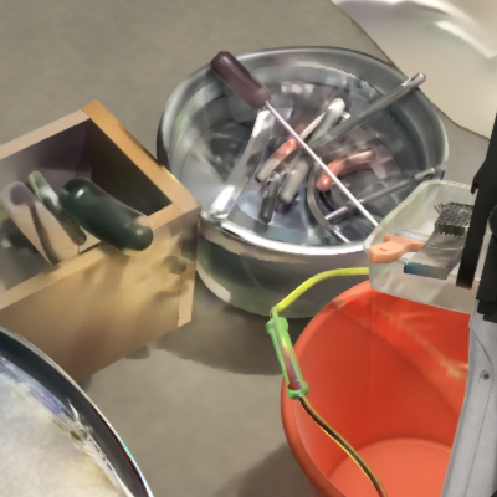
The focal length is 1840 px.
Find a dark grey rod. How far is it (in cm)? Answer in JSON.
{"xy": [362, 116], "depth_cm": 198.1}
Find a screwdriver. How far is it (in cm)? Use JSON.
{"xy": [255, 95], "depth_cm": 197.3}
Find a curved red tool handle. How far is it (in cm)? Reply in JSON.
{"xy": [336, 168], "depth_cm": 197.2}
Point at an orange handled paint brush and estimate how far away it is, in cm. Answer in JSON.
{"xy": [395, 249], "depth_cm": 139.5}
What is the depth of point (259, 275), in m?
1.91
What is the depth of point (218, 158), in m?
1.99
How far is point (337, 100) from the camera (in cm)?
203.1
